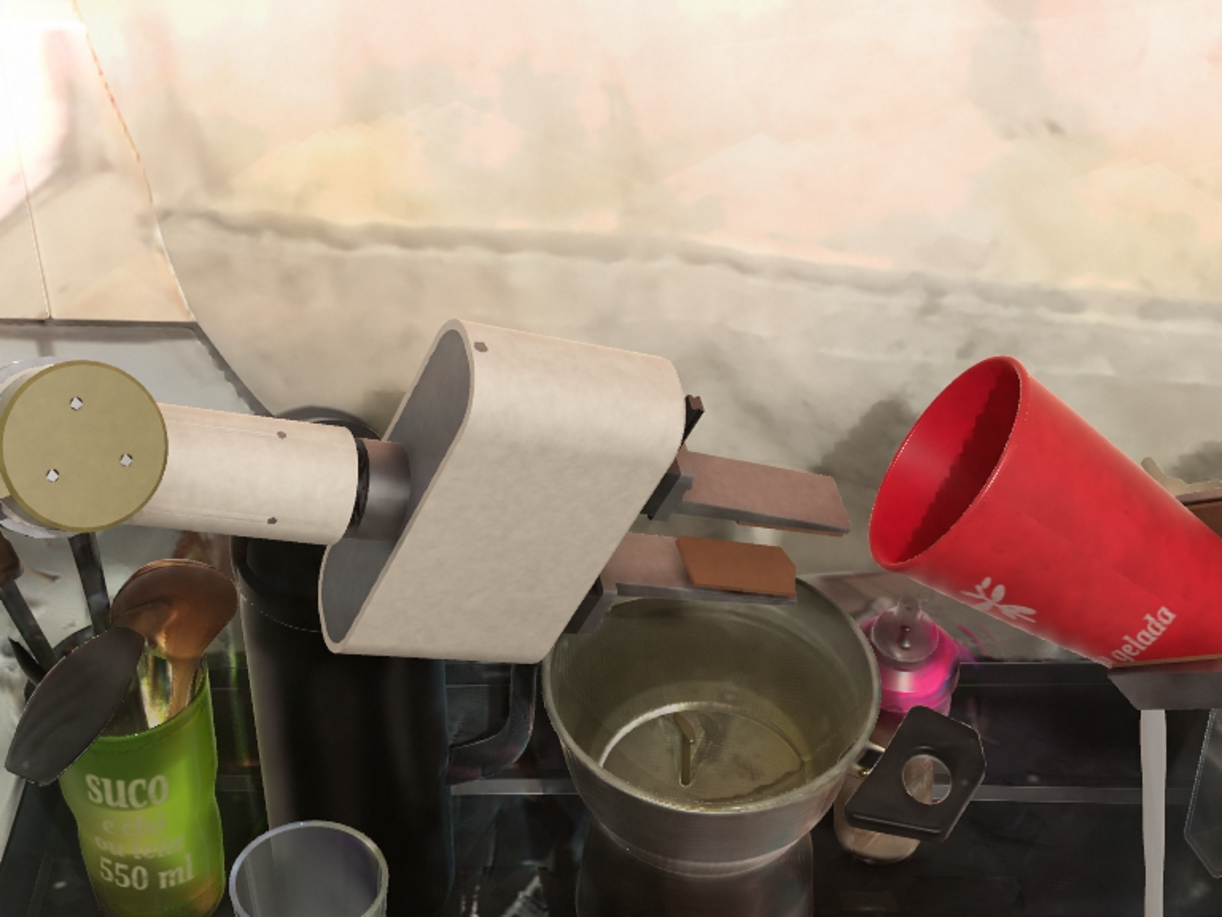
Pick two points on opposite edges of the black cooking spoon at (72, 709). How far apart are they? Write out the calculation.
True span: about 7.3 cm
Opposite edges: (9, 746), (138, 673)
Apparent span = sqrt((138 - 9)^2 + (746 - 673)^2) = 148 px
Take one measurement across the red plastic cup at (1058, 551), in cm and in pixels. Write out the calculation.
True span: about 8.1 cm
Opposite edges: (1024, 630), (1107, 439)
Apparent span = sqrt((1107 - 1024)^2 + (630 - 439)^2) = 208 px
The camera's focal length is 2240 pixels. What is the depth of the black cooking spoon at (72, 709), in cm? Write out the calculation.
Depth = focal length * true span / apparent span = 2240 * 7.3 / 148 = 110.5 cm
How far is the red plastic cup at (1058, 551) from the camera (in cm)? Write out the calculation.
Depth = focal length * true span / apparent span = 2240 * 8.1 / 208 = 87.2 cm
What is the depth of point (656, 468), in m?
0.787
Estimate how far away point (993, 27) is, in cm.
101.9
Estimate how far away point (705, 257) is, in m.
1.097
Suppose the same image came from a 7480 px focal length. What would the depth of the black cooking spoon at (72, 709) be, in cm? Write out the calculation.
Depth = focal length * true span / apparent span = 7480 * 7.3 / 148 = 368.9 cm
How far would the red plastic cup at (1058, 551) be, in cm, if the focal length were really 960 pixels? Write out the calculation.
Depth = focal length * true span / apparent span = 960 * 8.1 / 208 = 37.4 cm
